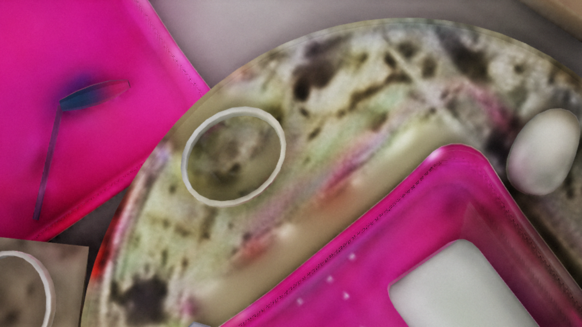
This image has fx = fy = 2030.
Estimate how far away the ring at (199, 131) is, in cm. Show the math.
Physical size ≈ 3.4 cm
Edge pixels: (194, 196), (273, 116)
Apparent size = √((273 - 194)² + (196 - 116)²) = 112 px
Depth = focal length · physical size / apparent size = 2030 · 3.4 / 112 = 61.6 cm
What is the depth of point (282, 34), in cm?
68.9
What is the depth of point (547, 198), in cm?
63.7
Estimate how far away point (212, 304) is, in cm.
63.4
